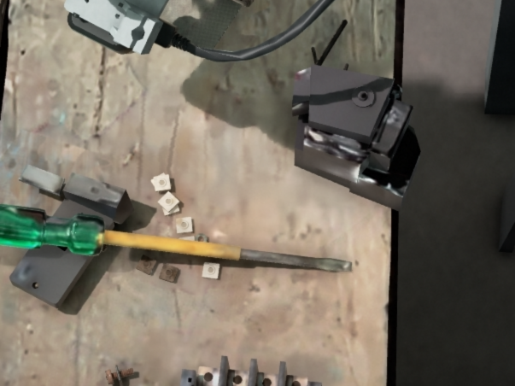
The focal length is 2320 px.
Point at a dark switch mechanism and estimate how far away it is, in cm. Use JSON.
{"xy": [341, 138], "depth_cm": 134.0}
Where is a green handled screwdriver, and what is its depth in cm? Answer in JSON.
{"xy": [32, 223], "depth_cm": 132.7}
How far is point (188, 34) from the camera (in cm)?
137.8
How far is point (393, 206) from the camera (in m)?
1.37
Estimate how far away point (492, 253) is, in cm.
207.9
